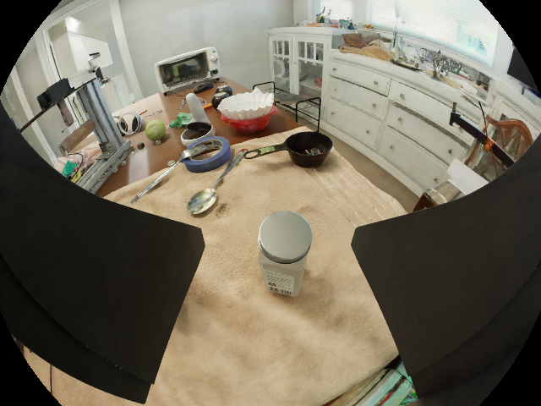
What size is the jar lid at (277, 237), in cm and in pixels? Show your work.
Physical size ≈ 4.2 cm
Edges: (258, 237), (312, 237)
Apparent size = 312 - 258 = 54 px
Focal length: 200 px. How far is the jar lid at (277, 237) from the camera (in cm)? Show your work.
Distance from the camera = focal length × physical size / apparent size = 200 × 4.2 / 54 = 15.6 cm
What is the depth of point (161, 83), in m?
0.848
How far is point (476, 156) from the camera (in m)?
0.743
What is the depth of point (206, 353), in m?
0.175
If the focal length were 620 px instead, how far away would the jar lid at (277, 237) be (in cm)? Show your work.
Distance from the camera = focal length × physical size / apparent size = 620 × 4.2 / 54 = 48.2 cm
